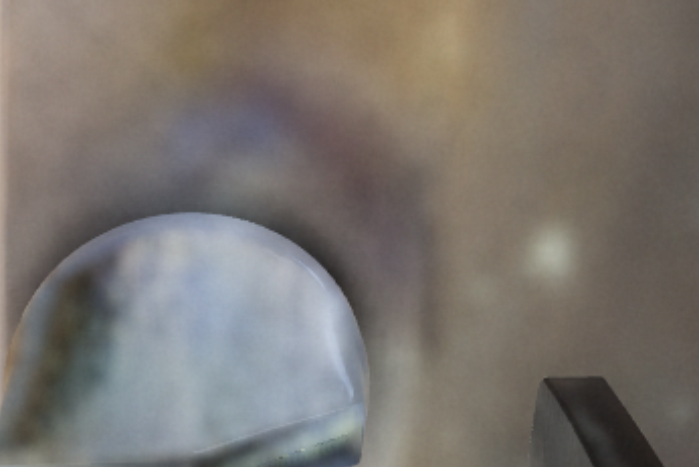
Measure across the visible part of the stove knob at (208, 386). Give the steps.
True span ≈ 4.5 cm
Endpoints: (8, 351), (367, 415)
Span in pixels = √((367 − 8)² + (415 − 351)²) = 365 px
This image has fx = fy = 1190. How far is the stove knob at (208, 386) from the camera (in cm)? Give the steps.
Depth = focal length × true span ÷ span in pixels = 1190 × 4.5 ÷ 365 = 14.7 cm
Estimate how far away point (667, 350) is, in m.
0.170
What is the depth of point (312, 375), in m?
0.143
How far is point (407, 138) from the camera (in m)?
0.151
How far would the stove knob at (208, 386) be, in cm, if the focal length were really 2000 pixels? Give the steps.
Depth = focal length × true span ÷ span in pixels = 2000 × 4.5 ÷ 365 = 24.7 cm
